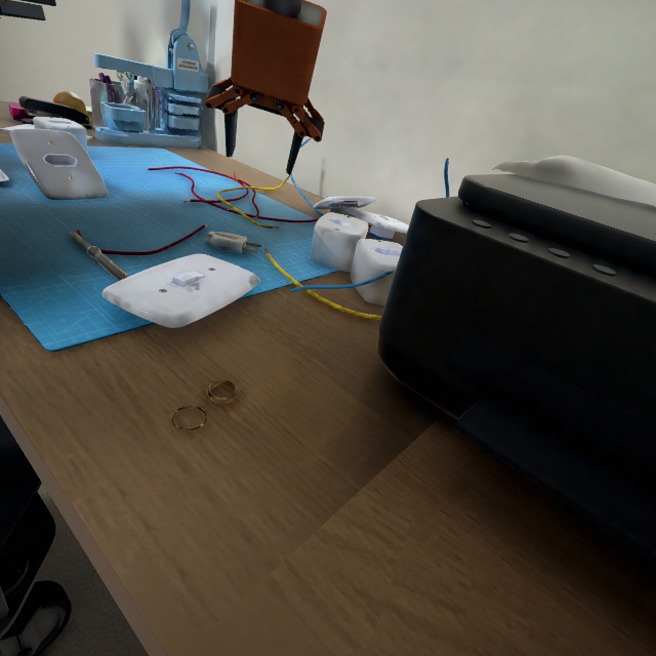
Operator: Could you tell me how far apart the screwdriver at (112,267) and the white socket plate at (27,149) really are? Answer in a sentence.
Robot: That's roughly 29.3 centimeters.
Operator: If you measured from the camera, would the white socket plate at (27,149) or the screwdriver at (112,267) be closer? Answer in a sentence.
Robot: The closer one is the screwdriver.
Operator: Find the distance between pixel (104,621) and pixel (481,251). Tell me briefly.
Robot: Just about 95.8 centimeters.
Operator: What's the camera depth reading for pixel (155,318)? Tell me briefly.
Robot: 31.0 centimeters from the camera.
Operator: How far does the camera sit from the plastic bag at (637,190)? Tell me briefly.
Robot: About 37.2 centimeters from the camera.
